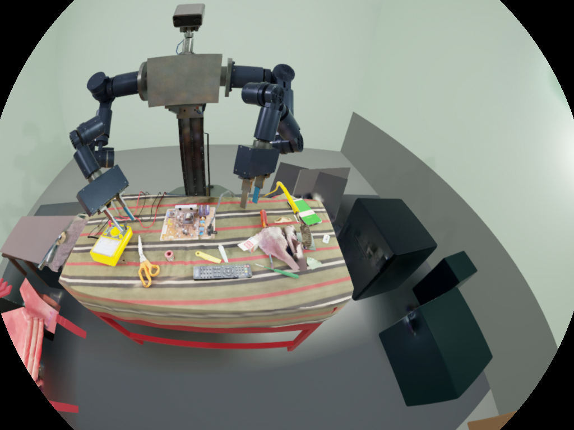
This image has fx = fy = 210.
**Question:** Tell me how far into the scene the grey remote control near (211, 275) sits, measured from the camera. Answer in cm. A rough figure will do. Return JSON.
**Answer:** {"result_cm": 55}

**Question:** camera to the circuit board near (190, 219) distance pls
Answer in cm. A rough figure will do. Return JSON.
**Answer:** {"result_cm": 69}

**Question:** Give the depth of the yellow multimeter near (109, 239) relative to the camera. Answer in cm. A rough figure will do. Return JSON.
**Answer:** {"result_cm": 51}

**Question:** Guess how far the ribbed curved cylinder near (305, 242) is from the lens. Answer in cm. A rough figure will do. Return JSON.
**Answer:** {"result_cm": 67}

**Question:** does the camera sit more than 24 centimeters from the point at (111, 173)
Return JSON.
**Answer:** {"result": true}

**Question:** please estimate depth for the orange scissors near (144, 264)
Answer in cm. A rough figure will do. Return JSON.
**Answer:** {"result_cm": 52}

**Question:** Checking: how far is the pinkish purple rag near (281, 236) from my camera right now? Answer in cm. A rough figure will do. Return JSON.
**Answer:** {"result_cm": 70}

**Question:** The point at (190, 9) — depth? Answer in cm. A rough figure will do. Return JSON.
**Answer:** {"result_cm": 41}

